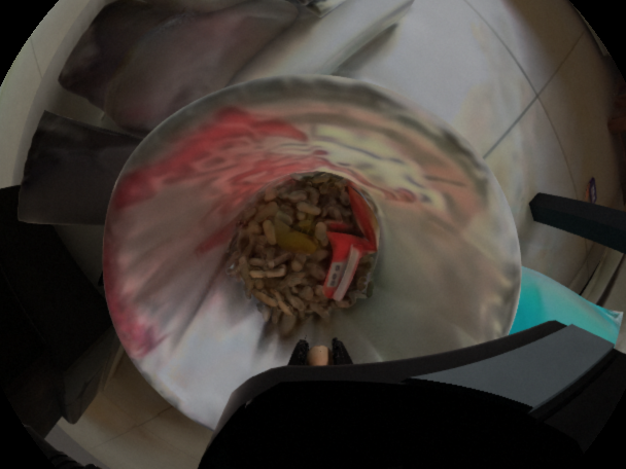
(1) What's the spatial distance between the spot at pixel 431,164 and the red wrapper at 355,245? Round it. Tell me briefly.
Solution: 6 in
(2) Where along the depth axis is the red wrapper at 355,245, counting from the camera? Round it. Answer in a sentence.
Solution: The depth is 10 in.
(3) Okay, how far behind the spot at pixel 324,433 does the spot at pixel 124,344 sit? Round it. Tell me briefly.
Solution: Roughly 4 in.
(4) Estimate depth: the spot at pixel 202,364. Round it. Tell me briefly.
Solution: 6 in, roughly.
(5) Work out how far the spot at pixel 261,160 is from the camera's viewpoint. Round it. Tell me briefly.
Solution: 7 in, roughly.
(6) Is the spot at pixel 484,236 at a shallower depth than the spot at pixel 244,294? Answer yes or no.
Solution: Yes.
